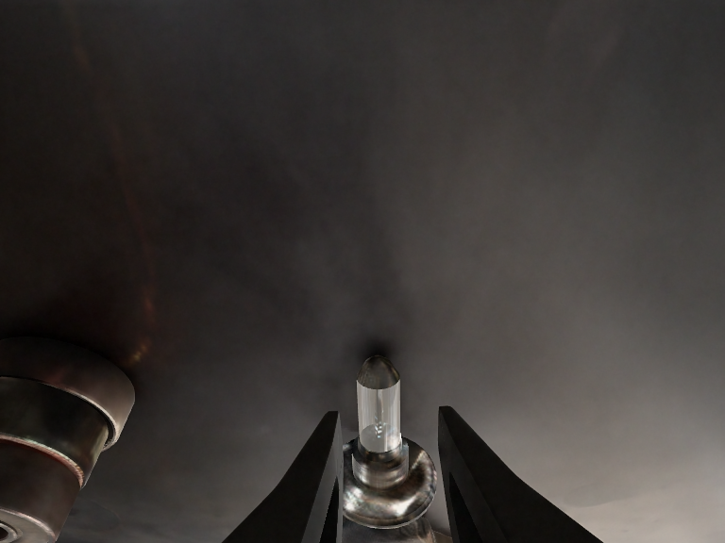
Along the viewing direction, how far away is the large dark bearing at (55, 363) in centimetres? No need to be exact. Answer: around 10 centimeters
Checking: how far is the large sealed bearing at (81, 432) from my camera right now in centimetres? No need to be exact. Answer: around 10 centimeters
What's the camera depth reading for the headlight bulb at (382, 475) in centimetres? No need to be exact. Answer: around 11 centimeters
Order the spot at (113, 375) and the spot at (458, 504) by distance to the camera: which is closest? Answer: the spot at (458, 504)
